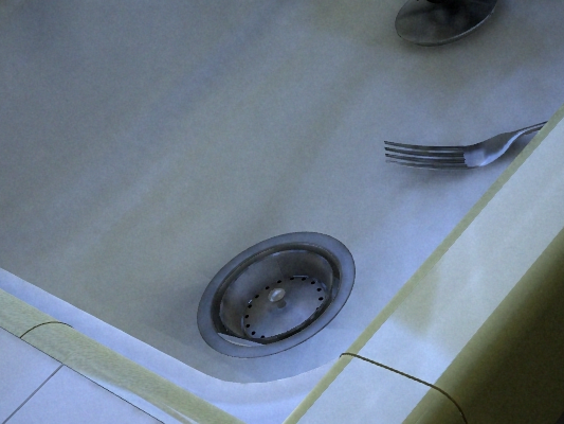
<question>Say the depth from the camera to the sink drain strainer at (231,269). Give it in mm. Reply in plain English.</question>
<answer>Approximately 772 mm.</answer>
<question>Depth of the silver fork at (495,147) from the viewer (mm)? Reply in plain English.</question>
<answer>I'd say 750 mm.</answer>
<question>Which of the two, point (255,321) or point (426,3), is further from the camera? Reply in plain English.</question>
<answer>point (426,3)</answer>
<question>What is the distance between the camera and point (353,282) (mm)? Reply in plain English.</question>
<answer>That's 718 mm.</answer>
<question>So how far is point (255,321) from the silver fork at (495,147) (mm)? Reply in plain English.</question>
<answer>I'd say 186 mm.</answer>
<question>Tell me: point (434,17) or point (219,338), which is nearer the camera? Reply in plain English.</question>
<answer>The closer one is point (219,338).</answer>
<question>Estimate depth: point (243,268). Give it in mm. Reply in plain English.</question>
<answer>About 774 mm from the camera.</answer>
